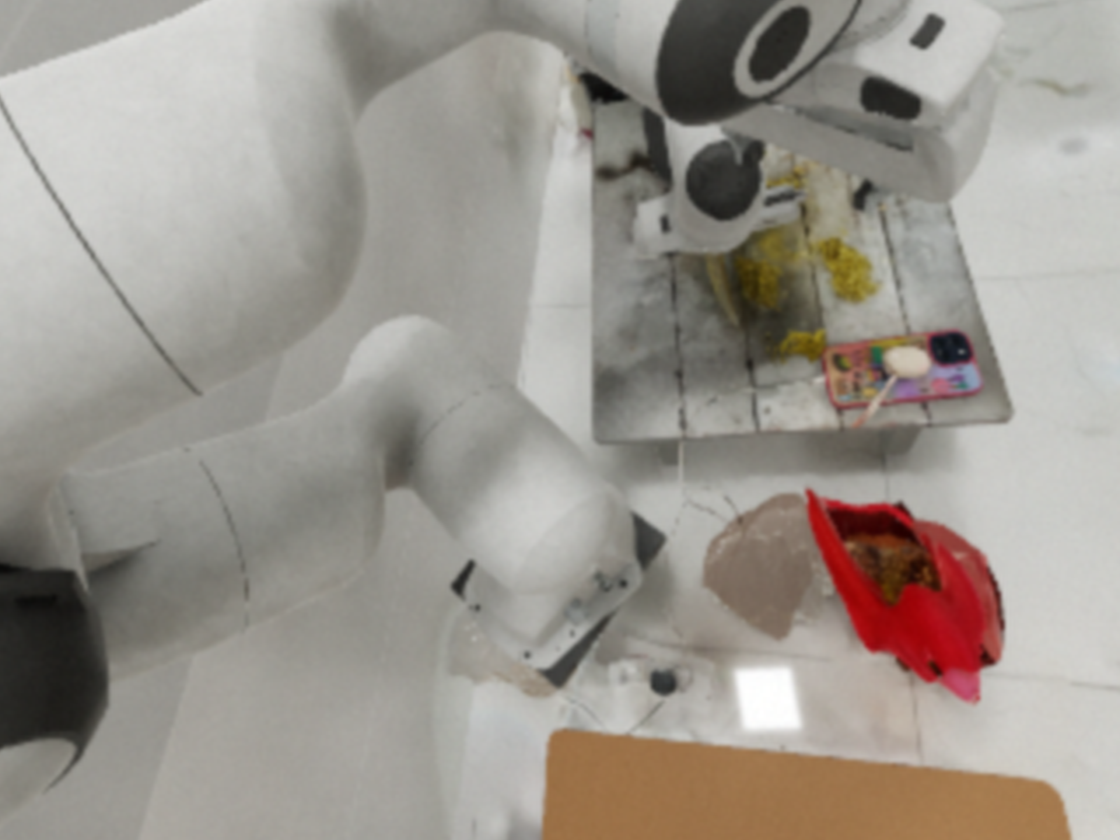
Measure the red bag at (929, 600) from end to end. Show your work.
Physical size ≈ 25.3 cm
Edge pixels: (816, 537), (1004, 642)
Size in pixels = √((1004 − 816)² + (642 − 537)²) = 215 px
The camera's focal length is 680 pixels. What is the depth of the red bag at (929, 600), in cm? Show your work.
Distance from the camera = focal length × physical size / size in pixels = 680 × 25.3 / 215 = 80.0 cm
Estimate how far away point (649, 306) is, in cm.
92.4
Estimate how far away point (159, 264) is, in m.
0.182
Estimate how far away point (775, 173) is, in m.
0.956
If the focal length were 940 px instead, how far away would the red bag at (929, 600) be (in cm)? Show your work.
Distance from the camera = focal length × physical size / size in pixels = 940 × 25.3 / 215 = 110.6 cm
